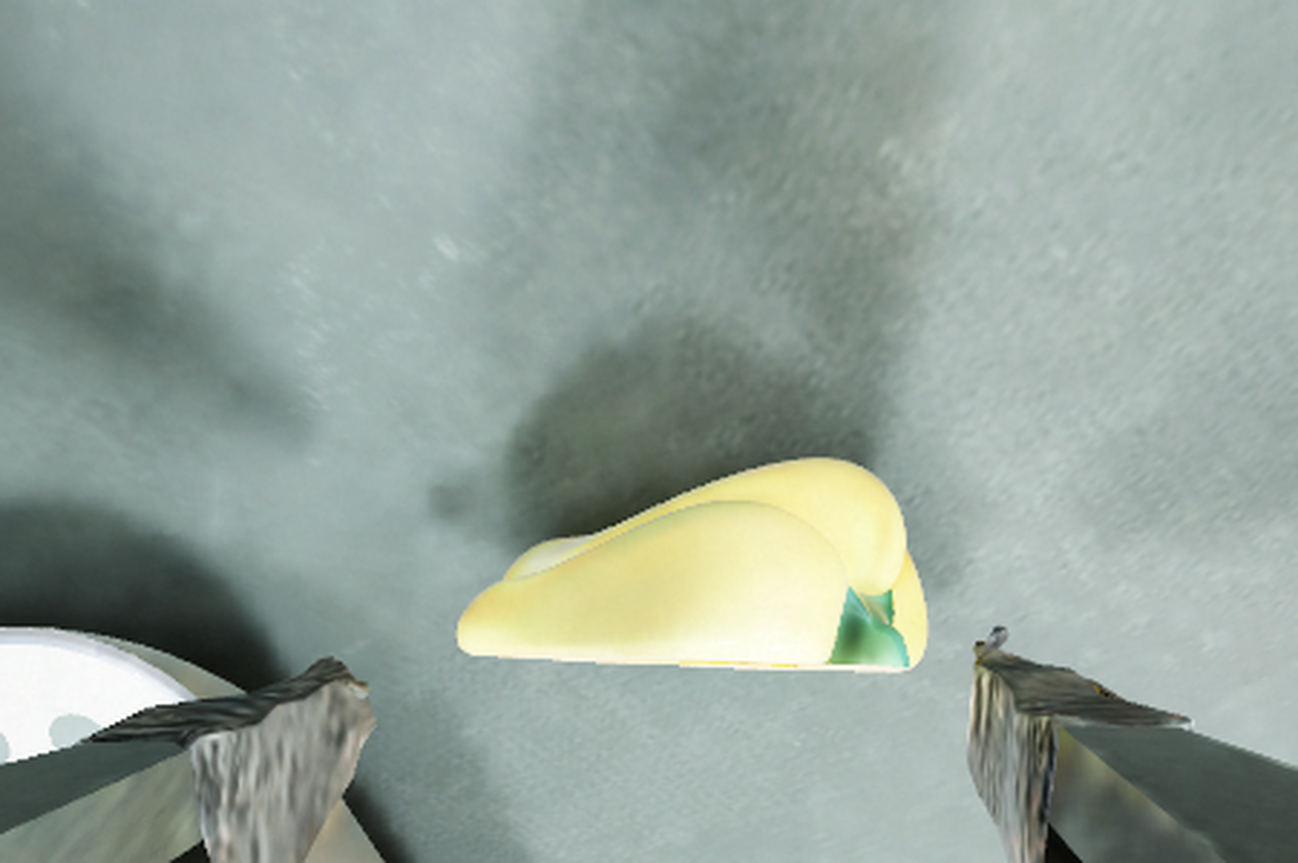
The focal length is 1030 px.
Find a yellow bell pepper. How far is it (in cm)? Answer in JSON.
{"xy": [833, 553], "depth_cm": 11.6}
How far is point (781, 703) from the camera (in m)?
0.18
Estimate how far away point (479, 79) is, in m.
0.11
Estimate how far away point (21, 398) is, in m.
0.14
